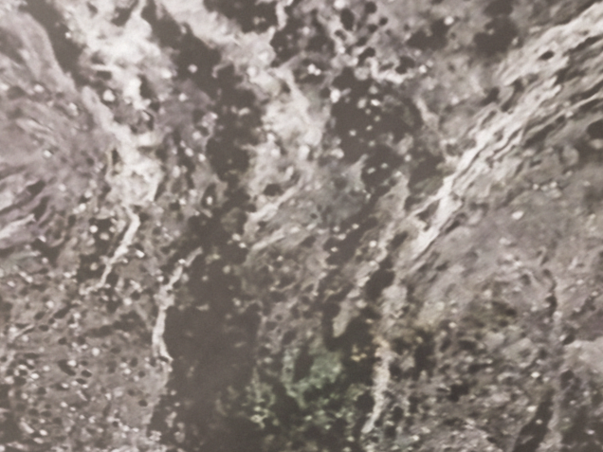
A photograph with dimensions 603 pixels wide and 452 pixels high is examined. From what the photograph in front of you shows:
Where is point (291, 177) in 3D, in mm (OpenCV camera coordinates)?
(-2, -11, 257)

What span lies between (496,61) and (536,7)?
0.014 meters

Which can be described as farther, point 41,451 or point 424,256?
point 41,451

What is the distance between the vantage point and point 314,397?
0.293 metres

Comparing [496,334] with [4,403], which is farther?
[4,403]

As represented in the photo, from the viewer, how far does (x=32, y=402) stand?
0.301 m

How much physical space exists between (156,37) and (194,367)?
8.8 cm

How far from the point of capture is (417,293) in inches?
10.71

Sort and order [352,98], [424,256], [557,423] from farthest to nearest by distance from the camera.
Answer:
1. [557,423]
2. [424,256]
3. [352,98]

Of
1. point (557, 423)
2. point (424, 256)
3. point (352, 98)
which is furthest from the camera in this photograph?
point (557, 423)

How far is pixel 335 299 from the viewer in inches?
10.83

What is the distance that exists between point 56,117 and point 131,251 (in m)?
0.037

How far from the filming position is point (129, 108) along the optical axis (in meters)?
0.251

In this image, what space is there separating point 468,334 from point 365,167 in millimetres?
52

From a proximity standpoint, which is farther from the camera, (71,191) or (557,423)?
(557,423)

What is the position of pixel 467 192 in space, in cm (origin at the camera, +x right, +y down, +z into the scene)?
(3.7, -0.7, 25.6)

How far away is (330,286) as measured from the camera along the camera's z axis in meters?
0.273

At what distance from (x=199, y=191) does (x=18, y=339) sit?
0.213ft

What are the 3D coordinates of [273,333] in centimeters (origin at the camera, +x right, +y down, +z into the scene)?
(-0.7, 2.6, 28.2)

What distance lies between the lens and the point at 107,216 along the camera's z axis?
0.876 ft

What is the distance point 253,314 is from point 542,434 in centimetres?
8.1

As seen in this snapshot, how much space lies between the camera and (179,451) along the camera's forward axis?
0.307 m

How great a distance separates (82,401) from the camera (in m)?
0.299
